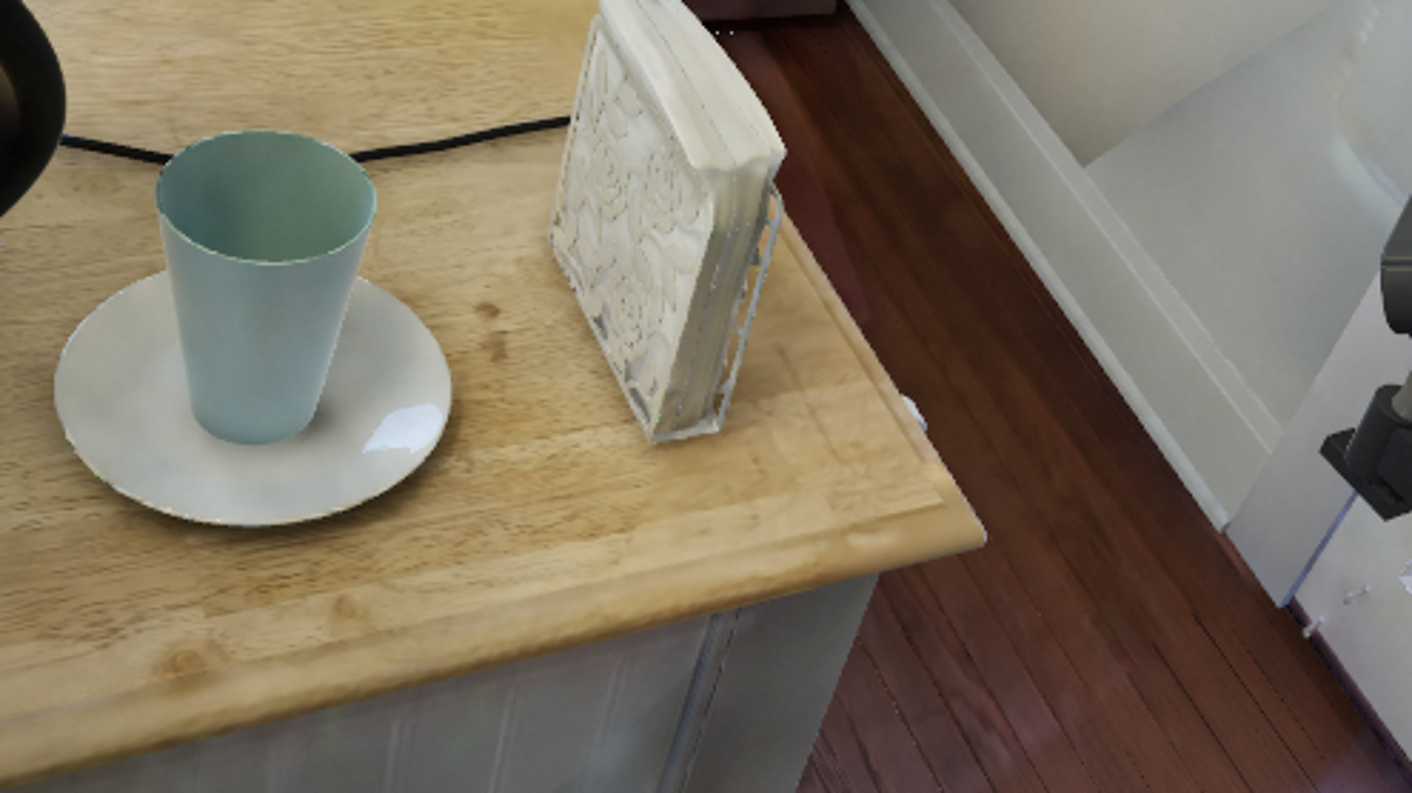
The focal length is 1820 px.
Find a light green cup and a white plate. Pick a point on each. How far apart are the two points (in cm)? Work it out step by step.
Light green cup: at (249, 332), depth: about 77.6 cm
White plate: at (335, 460), depth: about 84.3 cm
Offset in the image plane: about 6.4 cm
Depth offset = 84.3 - 77.6 = 6.7 cm
Straight-line distance = sqrt(offset in the image plane^2 + depth offset^2) = sqrt(6.4^2 + 6.7^2) = 9.3 cm
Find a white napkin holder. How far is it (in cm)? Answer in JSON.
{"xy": [677, 258], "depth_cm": 85.4}
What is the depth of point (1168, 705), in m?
2.07
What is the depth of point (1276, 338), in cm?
220.0
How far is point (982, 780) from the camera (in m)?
1.92
